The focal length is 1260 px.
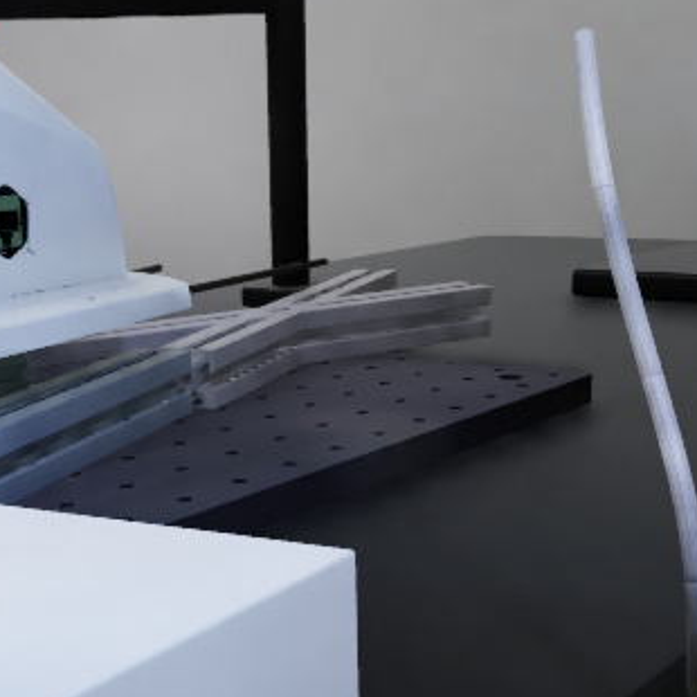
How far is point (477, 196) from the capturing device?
142.4cm

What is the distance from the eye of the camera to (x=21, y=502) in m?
0.376

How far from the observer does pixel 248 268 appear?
1.661 metres

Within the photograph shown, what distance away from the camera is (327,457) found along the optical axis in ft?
1.399

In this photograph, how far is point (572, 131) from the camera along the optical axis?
4.405 ft

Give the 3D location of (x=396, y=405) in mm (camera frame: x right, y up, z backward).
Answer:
(18, -23, -505)

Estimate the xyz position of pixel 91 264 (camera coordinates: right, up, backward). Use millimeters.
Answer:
(-90, 30, -438)

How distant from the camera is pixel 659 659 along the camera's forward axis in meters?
0.295

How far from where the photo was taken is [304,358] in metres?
0.595

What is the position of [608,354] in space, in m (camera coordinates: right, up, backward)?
(0.131, -0.005, -0.679)

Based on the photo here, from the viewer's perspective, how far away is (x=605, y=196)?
26.6 cm

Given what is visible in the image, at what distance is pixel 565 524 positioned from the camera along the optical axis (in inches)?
15.51
